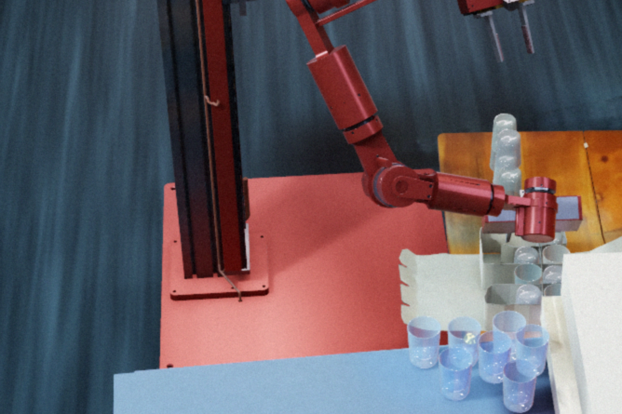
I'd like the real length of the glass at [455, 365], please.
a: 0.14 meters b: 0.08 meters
b: 0.08 meters
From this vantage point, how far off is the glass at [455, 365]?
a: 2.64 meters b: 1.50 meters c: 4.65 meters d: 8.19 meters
a: 2.64 meters
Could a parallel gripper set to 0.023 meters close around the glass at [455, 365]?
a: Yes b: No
b: No
